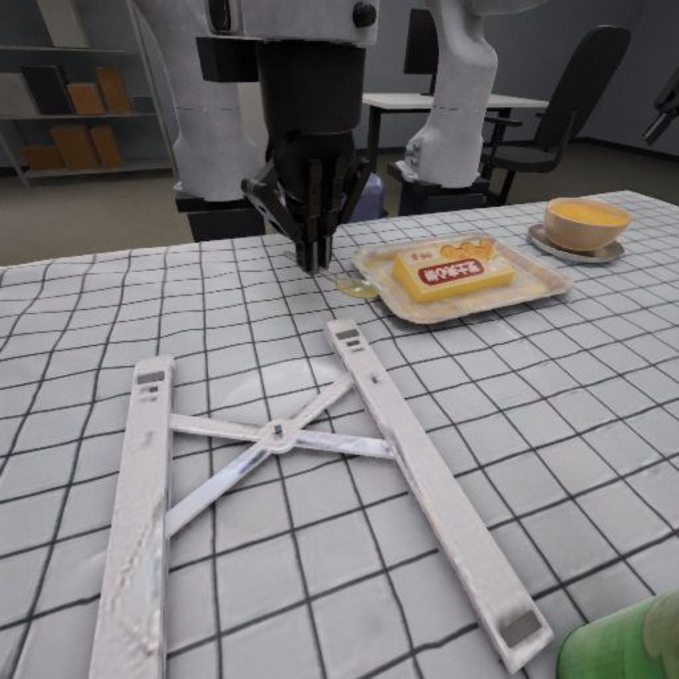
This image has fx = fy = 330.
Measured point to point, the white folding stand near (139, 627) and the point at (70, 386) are 8.6 inches apart.
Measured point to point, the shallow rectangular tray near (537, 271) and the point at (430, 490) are 14.9 inches apart.
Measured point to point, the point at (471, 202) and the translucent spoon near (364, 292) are 23.7 inches apart.
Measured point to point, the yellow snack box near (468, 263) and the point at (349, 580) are 15.0 inches apart.
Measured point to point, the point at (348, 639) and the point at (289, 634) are 1.2 inches apart.
